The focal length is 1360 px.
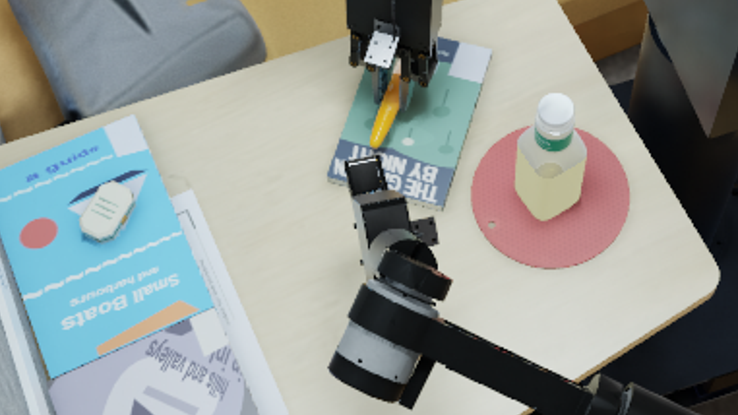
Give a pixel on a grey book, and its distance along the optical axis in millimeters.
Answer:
(184,412), 1426 millimeters

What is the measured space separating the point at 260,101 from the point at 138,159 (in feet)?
0.518

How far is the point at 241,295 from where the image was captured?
1.499m

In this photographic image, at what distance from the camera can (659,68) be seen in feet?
4.833

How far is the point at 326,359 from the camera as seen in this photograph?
4.798 feet

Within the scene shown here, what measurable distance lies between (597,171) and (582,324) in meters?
0.181

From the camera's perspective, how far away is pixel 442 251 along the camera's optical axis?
59.11 inches

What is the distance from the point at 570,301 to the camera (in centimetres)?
146.6

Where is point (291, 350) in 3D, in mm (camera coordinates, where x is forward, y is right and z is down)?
(1470, -83, 153)

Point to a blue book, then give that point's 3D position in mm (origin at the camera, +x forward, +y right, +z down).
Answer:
(45, 204), at (1534, -361, -4)

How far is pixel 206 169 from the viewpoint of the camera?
156.4 cm

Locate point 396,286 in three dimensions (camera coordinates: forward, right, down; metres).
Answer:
(1.008, 0.020, 0.058)

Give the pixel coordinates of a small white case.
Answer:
[101, 229]

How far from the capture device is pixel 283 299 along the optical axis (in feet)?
4.900

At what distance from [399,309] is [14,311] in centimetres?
54.1

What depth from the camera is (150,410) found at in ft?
4.692

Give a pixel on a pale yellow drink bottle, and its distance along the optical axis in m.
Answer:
(545,187), 1.412 m
